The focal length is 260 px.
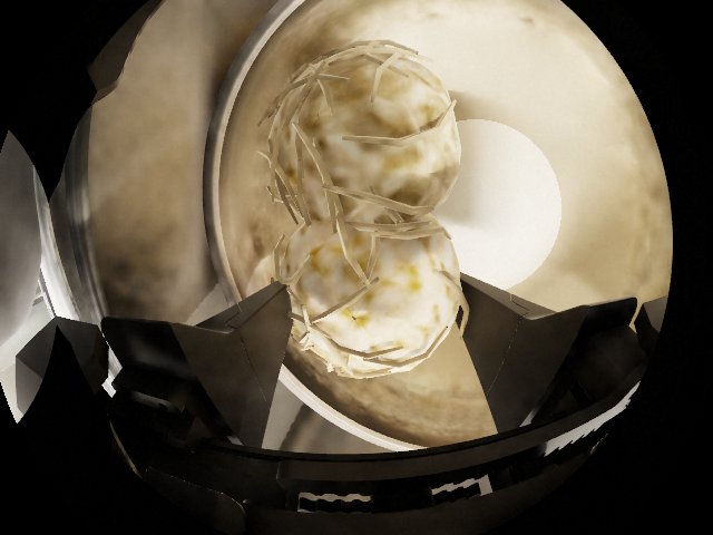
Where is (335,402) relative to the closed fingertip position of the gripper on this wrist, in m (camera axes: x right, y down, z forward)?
(-0.018, 0.063, 0.007)

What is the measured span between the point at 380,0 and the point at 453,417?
220mm

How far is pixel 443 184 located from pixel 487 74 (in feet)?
0.268

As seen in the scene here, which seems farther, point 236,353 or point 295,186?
point 295,186

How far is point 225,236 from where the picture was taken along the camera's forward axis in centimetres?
10.2

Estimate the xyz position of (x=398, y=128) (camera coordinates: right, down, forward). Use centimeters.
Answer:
(1.2, -4.1, 6.7)

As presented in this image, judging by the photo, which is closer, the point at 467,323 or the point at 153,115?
the point at 153,115

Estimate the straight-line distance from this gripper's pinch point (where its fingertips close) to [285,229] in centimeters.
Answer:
5.8

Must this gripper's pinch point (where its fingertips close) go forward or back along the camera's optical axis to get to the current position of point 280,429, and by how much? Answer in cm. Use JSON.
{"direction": "forward", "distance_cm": 12.7}

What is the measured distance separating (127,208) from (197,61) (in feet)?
0.199

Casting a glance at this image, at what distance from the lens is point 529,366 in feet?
0.187

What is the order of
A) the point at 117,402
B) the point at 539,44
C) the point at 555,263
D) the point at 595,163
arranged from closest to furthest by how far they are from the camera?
the point at 117,402 < the point at 539,44 < the point at 595,163 < the point at 555,263

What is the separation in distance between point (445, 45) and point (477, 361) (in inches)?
5.75

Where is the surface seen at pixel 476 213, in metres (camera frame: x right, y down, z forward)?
(0.067, -0.030, 0.131)

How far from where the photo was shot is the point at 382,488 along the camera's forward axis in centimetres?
2.9

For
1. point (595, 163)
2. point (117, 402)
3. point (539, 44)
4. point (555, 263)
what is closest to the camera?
point (117, 402)

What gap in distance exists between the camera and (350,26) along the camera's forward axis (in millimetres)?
81

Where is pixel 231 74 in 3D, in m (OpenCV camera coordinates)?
(-0.047, -0.073, 0.070)

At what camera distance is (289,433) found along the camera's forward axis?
273 millimetres

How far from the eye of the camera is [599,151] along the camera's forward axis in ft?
0.278

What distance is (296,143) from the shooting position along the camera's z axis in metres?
0.077

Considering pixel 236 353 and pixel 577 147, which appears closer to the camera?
pixel 236 353

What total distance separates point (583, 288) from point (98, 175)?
0.228 m

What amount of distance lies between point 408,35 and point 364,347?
0.144m

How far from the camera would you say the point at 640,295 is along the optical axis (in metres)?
0.080

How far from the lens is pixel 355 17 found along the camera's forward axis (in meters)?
0.077

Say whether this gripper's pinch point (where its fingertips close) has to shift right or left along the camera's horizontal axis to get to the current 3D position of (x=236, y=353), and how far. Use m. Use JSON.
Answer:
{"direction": "left", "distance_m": 0.039}
